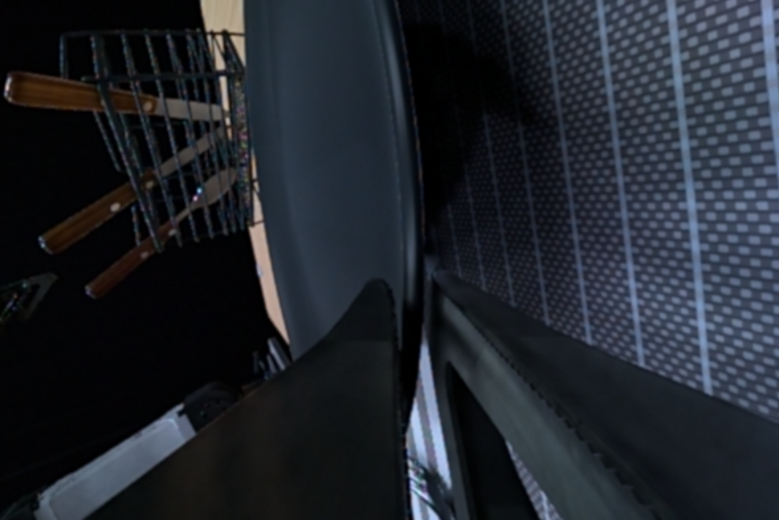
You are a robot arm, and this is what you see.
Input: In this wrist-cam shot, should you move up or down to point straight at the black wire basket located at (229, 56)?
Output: up
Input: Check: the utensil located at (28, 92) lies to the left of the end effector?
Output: Yes
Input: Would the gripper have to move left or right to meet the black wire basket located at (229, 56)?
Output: left
